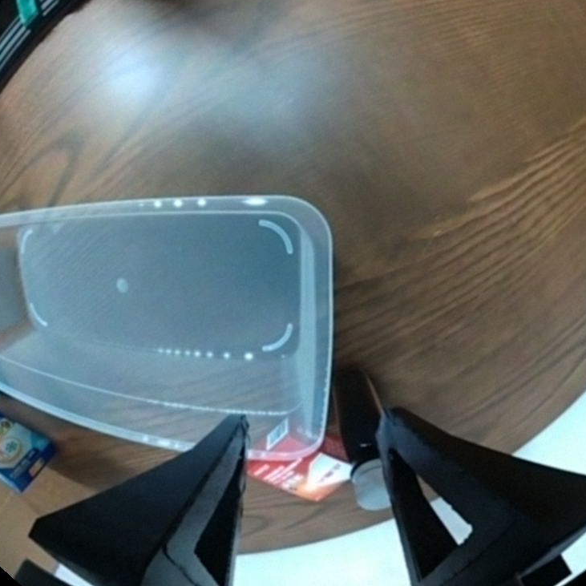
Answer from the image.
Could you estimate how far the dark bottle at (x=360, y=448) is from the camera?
roughly 16.2 centimetres
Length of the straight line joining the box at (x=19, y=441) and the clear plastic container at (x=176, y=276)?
roughly 41.7 centimetres
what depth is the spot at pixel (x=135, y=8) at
roughly 14.3 centimetres
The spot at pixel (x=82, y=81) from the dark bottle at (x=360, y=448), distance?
roughly 36.2 centimetres
